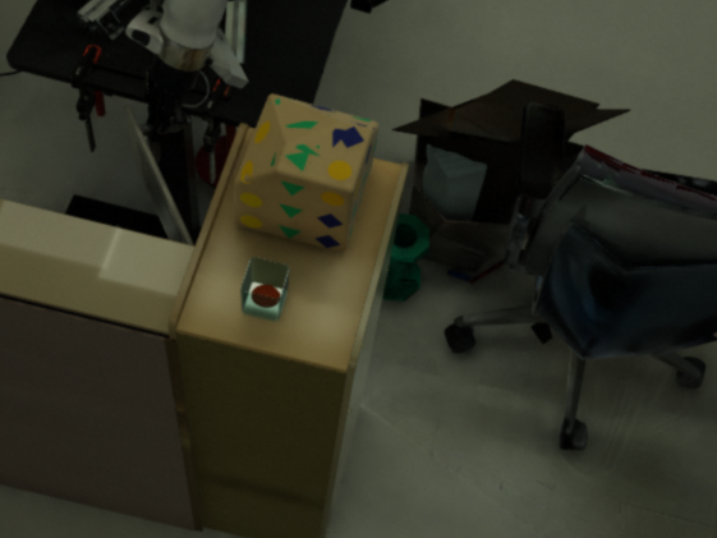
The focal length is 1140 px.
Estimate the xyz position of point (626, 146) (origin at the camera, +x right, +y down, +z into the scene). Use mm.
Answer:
(761, -348, 3195)

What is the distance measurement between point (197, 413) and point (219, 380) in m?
0.170

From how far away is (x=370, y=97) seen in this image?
3205 millimetres

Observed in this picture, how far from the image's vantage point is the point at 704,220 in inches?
75.91

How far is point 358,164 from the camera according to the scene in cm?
165.2

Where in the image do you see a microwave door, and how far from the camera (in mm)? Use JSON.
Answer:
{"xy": [161, 194], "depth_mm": 1884}

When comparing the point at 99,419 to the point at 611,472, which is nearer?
the point at 99,419

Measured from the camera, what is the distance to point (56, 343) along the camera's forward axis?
182.6cm

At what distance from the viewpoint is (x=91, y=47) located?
2.284 m

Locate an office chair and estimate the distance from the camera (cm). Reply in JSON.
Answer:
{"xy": [651, 260], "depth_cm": 224.8}

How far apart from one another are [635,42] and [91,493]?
2030 millimetres

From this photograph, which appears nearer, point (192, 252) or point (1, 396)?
point (192, 252)

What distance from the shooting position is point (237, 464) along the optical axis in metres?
2.149

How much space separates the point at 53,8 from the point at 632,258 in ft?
4.179

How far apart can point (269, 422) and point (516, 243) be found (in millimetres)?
757

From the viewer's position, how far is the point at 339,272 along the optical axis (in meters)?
1.767

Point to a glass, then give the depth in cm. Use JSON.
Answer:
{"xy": [276, 272], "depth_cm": 170.4}

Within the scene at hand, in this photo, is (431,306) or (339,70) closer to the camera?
(431,306)

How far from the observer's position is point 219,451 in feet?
6.925

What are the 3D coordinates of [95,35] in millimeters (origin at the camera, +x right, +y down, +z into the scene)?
(-516, -460, 2291)
